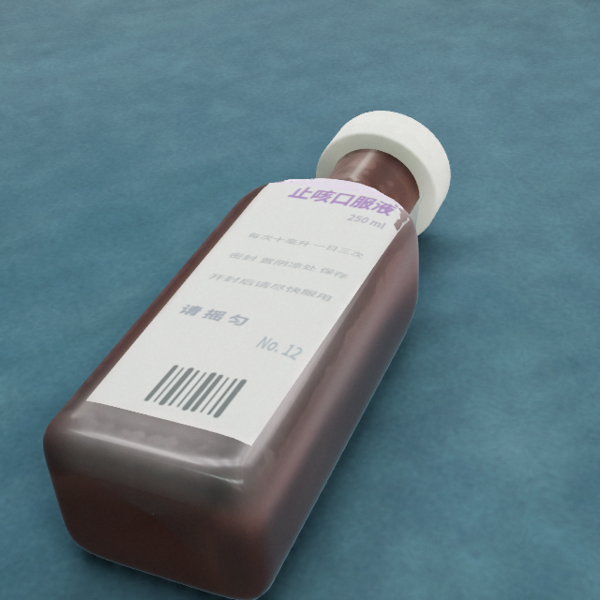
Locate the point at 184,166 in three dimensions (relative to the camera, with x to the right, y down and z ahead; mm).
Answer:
(-44, -51, 406)

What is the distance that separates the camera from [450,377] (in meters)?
0.30

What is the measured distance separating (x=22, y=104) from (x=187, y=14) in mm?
110

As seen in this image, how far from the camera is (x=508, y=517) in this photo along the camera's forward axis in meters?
0.26

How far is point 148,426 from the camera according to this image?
0.747ft

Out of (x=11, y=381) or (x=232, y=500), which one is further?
(x=11, y=381)

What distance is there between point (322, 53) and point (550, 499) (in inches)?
10.83

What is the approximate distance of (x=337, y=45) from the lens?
1.596 feet

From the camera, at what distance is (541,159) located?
0.39 meters

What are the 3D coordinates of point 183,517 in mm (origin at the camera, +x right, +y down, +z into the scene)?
(-25, 46, 229)

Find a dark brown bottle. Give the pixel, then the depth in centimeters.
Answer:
(294, 301), 25.9 centimeters

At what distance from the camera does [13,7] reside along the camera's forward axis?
55.3 cm

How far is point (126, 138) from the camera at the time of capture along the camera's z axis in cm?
42.8

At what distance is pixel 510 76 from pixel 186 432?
0.28 metres

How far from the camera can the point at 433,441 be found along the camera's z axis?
0.920 ft

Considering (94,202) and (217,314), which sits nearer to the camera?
(217,314)

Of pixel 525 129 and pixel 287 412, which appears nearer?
pixel 287 412

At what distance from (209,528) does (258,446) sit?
0.069 feet
